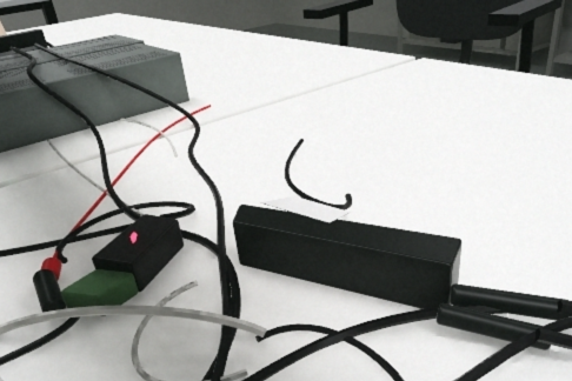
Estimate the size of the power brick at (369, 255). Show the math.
True size ≈ 12.3 cm
Edges: (233, 222), (458, 277)
Apparent size = sqrt((458 - 233)^2 + (277 - 222)^2) = 232 px
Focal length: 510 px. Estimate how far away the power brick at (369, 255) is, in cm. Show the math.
Distance = focal length * true size / apparent size = 510 * 12.3 / 232 = 27.0 cm
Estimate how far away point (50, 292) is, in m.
0.275
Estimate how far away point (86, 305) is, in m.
0.269
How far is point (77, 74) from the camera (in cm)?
54.0
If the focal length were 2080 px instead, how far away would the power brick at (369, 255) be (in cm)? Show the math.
Distance = focal length * true size / apparent size = 2080 * 12.3 / 232 = 110.3 cm
